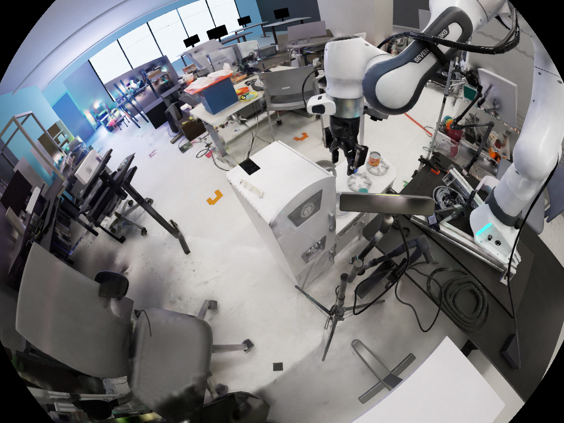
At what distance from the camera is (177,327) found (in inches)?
31.86

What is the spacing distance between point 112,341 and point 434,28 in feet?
4.81

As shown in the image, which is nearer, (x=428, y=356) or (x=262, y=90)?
(x=428, y=356)

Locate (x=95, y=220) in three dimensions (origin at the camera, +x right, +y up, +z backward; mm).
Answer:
(-1085, -53, -909)

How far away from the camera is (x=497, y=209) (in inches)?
14.77

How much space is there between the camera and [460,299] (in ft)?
1.48

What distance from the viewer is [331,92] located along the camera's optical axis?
15.42 inches

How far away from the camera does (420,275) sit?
0.53m

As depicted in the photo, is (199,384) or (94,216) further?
(94,216)

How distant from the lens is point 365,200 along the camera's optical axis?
337 millimetres

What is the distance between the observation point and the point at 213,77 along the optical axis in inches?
62.92

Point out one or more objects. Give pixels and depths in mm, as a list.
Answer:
- fridge door (299, 215): 641 mm
- blue box (217, 96): 1557 mm
- toy freezer door (322, 264): 1119 mm
- grey chair (107, 339): 639 mm

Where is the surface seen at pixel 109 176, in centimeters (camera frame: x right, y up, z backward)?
(-104.8, 21.2, -98.8)

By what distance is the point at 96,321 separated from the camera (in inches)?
24.32

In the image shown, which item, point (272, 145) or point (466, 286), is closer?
point (466, 286)

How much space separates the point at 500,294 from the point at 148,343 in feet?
4.83

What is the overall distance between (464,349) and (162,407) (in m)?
1.66

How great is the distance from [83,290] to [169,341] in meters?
0.47
